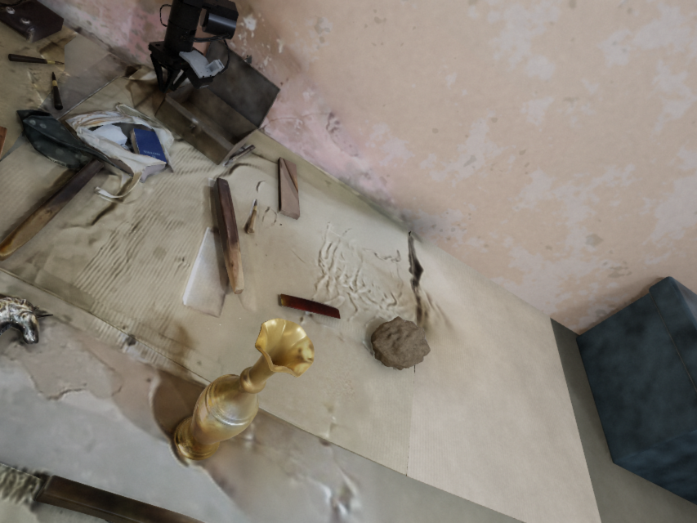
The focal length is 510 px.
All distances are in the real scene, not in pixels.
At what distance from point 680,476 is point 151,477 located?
1406mm

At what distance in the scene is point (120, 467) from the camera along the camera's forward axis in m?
0.715

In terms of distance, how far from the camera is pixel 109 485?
27.32 inches

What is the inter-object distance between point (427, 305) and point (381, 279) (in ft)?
0.502

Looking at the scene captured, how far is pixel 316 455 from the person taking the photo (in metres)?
0.898

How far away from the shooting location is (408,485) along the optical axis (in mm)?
970

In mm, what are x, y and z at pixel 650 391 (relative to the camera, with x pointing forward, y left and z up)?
(1397, -834, -359)

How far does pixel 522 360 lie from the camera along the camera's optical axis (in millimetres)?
1453

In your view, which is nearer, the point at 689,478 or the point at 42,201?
the point at 42,201

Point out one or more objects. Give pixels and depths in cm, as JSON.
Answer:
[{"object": "white cloth bag", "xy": [153, 167], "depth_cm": 106.6}, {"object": "long wooden block", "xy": [224, 199], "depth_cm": 109.7}, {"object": "brass vase", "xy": [239, 403], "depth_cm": 68.0}, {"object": "open box", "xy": [225, 112], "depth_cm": 128.8}]

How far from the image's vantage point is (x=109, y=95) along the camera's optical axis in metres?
1.154

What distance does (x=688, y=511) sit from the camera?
57.96 inches

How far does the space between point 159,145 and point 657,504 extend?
5.220 feet

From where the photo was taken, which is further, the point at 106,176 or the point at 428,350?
the point at 428,350

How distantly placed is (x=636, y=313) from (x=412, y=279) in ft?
2.439

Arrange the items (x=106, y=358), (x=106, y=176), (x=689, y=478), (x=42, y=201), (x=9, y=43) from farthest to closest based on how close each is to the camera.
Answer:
(x=689, y=478)
(x=9, y=43)
(x=106, y=176)
(x=42, y=201)
(x=106, y=358)

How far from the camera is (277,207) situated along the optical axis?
1246 mm

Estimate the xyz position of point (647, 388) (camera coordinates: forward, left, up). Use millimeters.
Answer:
(1410, -832, -353)
